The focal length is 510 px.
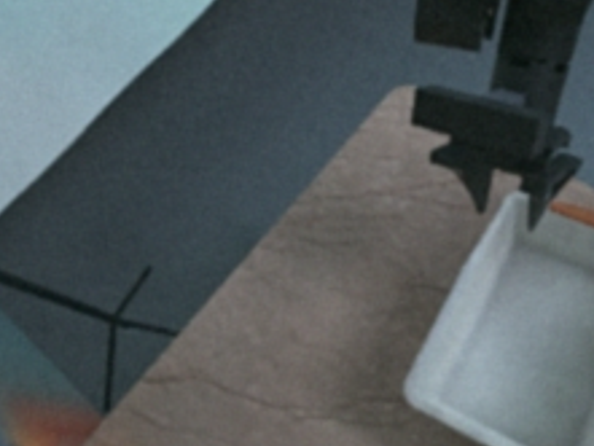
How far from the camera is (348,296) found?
0.660m

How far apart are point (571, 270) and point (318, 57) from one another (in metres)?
1.432

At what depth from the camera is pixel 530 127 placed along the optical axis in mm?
304

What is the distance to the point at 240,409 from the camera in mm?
642

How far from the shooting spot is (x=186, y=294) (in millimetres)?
1607

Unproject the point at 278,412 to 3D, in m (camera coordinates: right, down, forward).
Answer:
(-0.019, 0.236, 0.625)

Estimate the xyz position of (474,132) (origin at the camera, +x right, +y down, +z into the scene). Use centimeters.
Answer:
(12.0, -5.9, 33.1)

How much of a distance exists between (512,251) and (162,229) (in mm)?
1314

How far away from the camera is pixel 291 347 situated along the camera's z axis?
0.655m

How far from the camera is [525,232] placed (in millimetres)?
593

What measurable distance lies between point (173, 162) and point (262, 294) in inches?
48.24

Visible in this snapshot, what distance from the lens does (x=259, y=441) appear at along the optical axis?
24.28 inches

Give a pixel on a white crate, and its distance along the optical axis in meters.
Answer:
(560, 361), 0.539 meters

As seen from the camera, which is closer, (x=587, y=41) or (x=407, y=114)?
(x=407, y=114)

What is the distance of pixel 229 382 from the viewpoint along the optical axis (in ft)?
2.170

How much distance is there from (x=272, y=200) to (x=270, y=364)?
1032 millimetres
